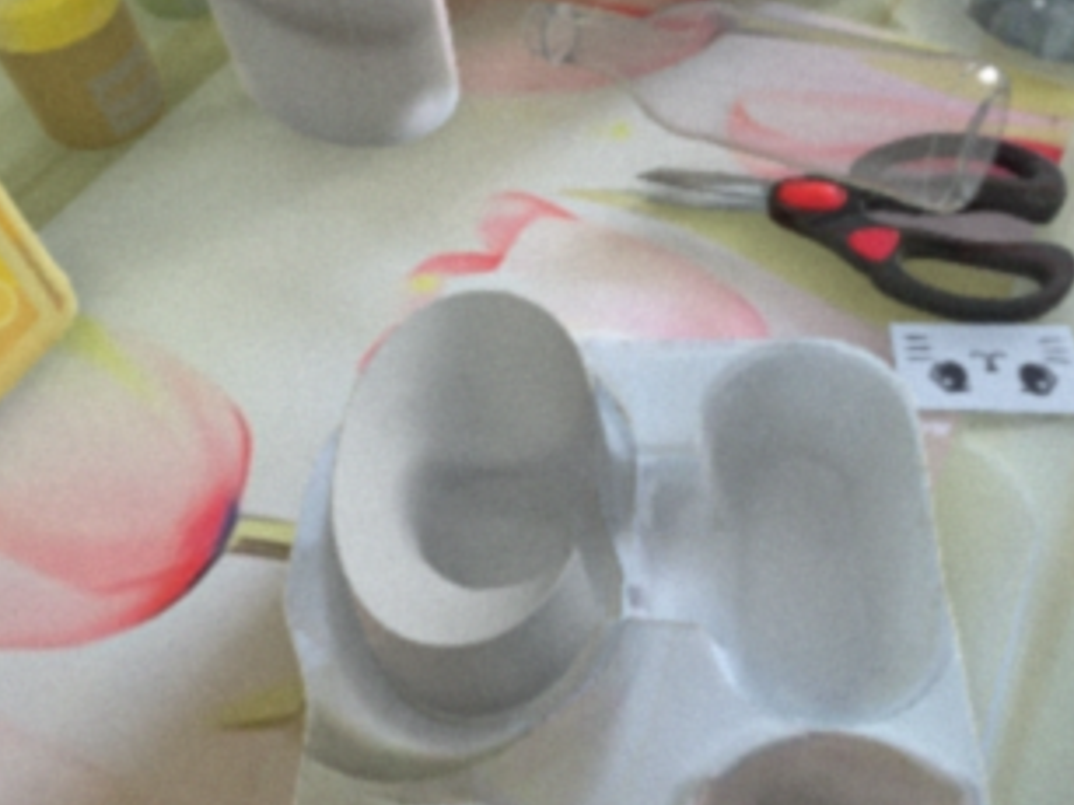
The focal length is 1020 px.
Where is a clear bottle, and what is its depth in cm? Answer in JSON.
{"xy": [848, 85], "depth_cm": 38.8}
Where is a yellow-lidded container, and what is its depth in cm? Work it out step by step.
Position in the image: (110, 71)
Edges: (28, 109), (149, 49)
Size in the image = √((149 − 28)² + (109 − 49)²) = 135 px
Real size ≈ 5.9 cm
Distance = focal length × real size ÷ size in the image = 1020 × 5.9 ÷ 135 = 44.6 cm
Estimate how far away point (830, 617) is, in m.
0.33
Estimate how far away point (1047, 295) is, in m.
0.39
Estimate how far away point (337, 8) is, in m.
0.41
